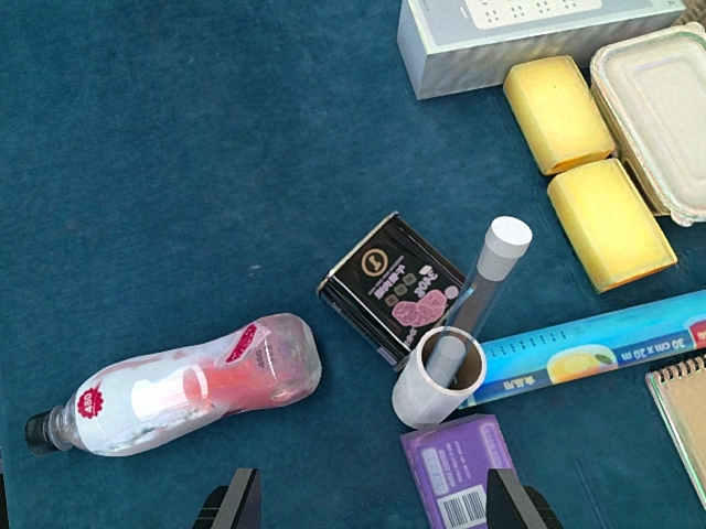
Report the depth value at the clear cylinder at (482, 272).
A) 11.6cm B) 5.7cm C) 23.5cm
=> C
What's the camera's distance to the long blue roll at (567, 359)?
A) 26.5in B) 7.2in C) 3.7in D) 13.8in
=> D
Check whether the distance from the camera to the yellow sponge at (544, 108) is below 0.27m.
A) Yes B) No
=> B
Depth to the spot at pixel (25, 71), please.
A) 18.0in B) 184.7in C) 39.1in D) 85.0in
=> A
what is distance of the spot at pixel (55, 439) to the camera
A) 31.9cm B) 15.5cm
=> A
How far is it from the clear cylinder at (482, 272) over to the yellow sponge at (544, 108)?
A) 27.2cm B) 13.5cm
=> A
